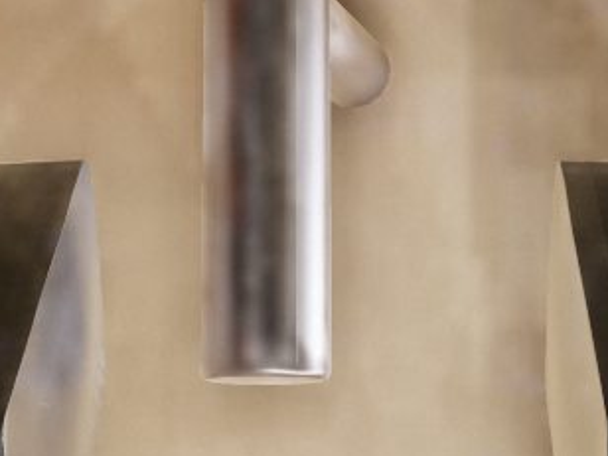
Of the two, point 516,389 and point 16,330, the one nearest the camera is point 16,330.
Depth-wise, of point 563,253 and point 301,431, the nearer is point 563,253.
Measured from the camera, point 6,299 is twelve centimetres away.
The picture puts point 303,137 at a depth of sixteen centimetres.
distance from point 516,389 to point 180,52 is roughly six centimetres
